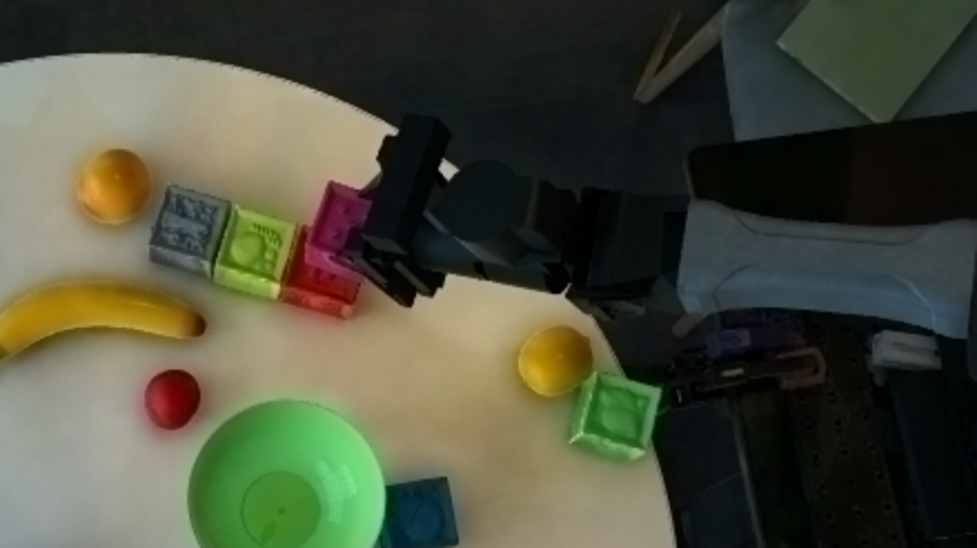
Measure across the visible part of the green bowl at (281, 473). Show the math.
Actual span ~ 15.2 cm
Edge pixels: (187, 498), (384, 498)
Apparent span = 384 - 187 = 197 px
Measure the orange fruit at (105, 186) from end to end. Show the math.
Actual span ~ 5.9 cm
Edge pixels: (77, 186), (151, 186)
Apparent span = 151 - 77 = 74 px
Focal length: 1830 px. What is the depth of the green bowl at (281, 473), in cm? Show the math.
Distance from the camera = focal length * actual span / apparent span = 1830 * 15.2 / 197 = 141.2 cm
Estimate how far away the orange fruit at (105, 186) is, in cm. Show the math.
Distance from the camera = focal length * actual span / apparent span = 1830 * 5.9 / 74 = 145.9 cm
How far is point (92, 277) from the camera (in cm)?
151.2
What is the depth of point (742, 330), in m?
1.53
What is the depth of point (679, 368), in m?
1.59
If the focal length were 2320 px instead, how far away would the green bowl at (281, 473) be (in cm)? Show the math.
Distance from the camera = focal length * actual span / apparent span = 2320 * 15.2 / 197 = 179.0 cm
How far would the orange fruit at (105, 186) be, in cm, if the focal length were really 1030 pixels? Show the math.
Distance from the camera = focal length * actual span / apparent span = 1030 * 5.9 / 74 = 82.1 cm
